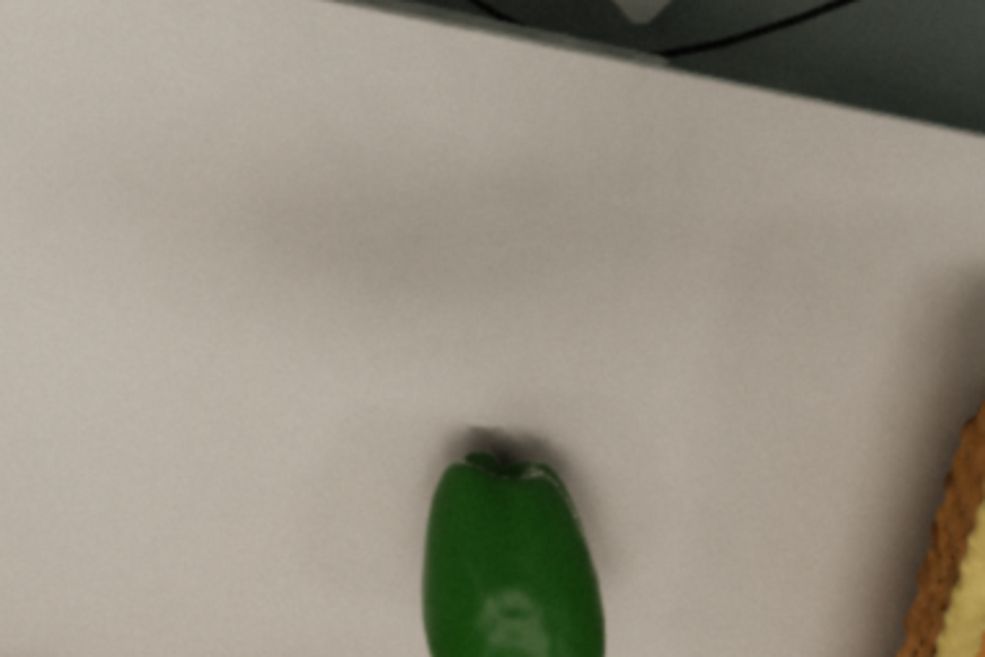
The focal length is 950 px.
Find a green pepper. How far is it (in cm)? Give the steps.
Location: (495, 622)
Endpoints: (421, 596), (596, 567)
Apparent span = sqrt((596 - 421)^2 + (596 - 567)^2) = 177 px
Real span: about 7.4 cm
Depth = focal length * real span / apparent span = 950 * 7.4 / 177 = 39.7 cm
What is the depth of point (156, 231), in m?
0.397
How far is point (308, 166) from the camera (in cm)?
38.4
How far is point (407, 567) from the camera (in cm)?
47.5
